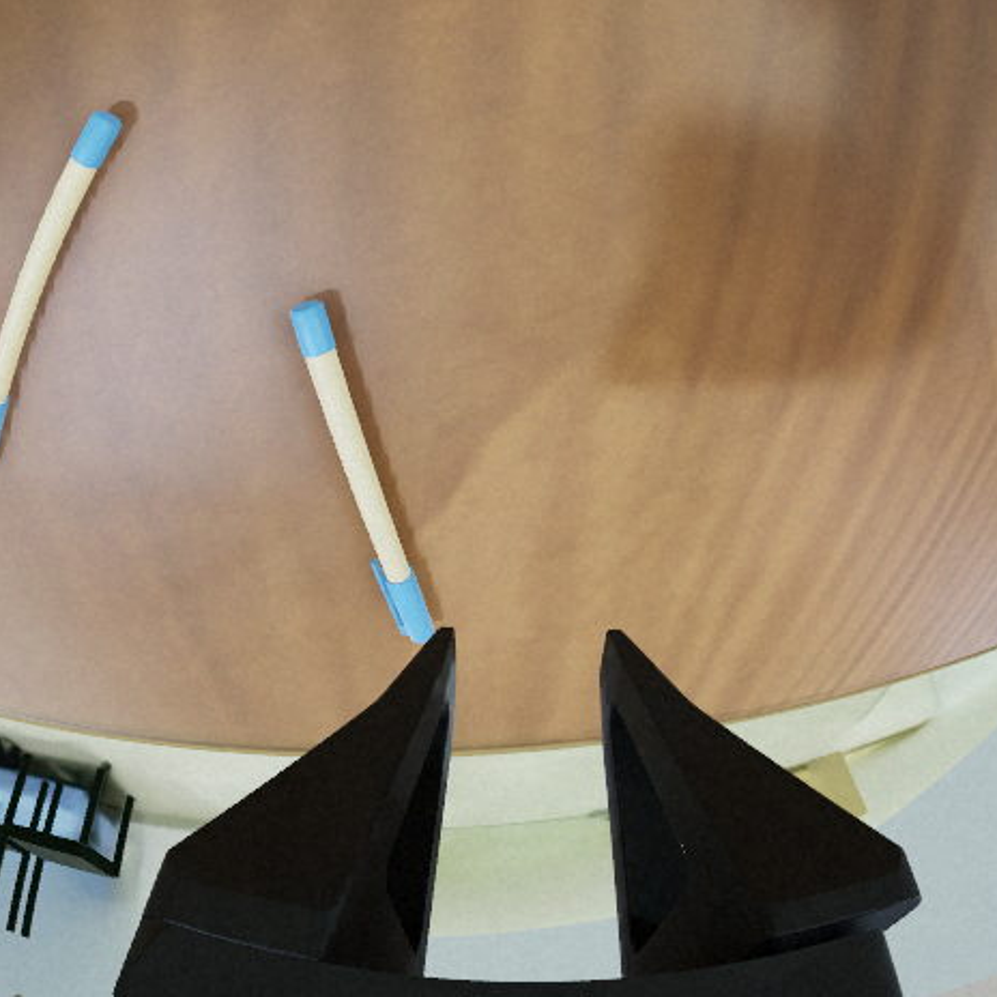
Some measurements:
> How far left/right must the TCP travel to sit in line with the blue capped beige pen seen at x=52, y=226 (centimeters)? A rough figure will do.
I'd say 13 cm to the left.
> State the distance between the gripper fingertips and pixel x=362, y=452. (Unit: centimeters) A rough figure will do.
Estimated at 8 cm.
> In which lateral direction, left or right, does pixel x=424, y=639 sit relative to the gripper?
Left!
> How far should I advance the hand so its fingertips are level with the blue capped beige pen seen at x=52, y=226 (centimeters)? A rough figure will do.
4 cm from the fingertips.
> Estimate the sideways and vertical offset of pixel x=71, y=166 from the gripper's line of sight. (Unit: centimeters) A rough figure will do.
12 cm to the left and 11 cm up, roughly.
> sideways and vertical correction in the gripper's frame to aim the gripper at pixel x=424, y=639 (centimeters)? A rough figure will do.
In the end effector's frame, pointing the fingers straight at pixel x=424, y=639 calls for a shift of 4 cm to the left and 7 cm down.
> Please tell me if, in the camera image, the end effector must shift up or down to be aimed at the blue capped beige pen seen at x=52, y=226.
It has to go up to point at the blue capped beige pen seen at x=52, y=226.
